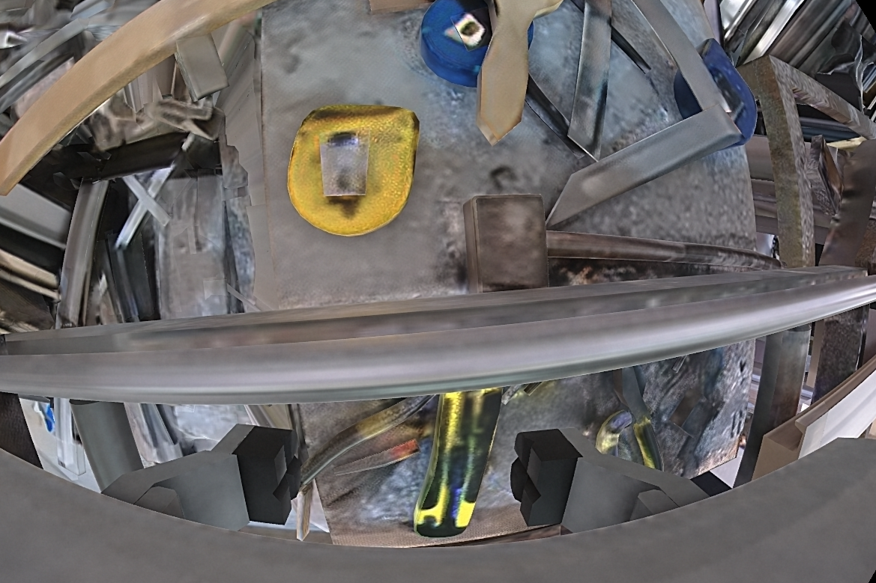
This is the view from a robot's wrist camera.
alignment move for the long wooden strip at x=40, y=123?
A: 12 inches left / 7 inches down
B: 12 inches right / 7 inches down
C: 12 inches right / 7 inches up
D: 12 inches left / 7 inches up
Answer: D
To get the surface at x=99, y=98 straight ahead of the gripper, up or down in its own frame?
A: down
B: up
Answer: B
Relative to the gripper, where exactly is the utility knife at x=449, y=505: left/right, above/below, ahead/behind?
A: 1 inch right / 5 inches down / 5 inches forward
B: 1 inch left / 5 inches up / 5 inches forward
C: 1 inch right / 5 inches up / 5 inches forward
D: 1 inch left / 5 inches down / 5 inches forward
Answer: A
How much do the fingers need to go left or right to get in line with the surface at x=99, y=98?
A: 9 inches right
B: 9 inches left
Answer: B
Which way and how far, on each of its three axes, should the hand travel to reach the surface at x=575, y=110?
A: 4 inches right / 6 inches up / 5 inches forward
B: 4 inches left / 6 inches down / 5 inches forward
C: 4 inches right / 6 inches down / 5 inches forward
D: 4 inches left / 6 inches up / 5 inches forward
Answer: A
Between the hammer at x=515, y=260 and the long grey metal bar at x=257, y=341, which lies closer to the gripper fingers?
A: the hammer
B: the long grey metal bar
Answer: B
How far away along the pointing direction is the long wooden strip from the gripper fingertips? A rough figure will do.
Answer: 5 inches.
